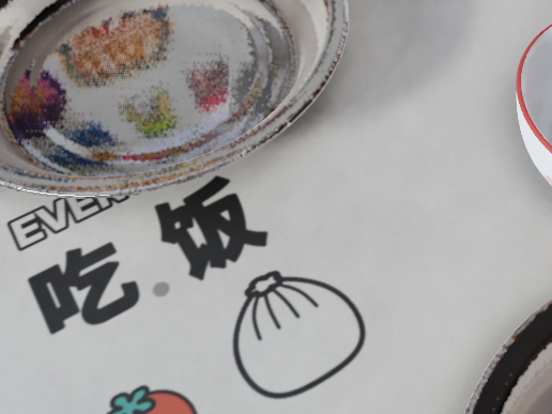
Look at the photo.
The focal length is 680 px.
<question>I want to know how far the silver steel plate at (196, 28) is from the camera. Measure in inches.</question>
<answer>11.5 inches</answer>
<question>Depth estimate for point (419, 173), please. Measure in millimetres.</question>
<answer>241 millimetres</answer>
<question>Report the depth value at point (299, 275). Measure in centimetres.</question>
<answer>22.3 centimetres</answer>
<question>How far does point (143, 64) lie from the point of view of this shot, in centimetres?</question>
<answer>28.2 centimetres</answer>
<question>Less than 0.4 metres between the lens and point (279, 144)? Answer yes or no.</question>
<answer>Yes</answer>
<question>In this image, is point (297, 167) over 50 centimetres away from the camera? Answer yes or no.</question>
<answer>No</answer>
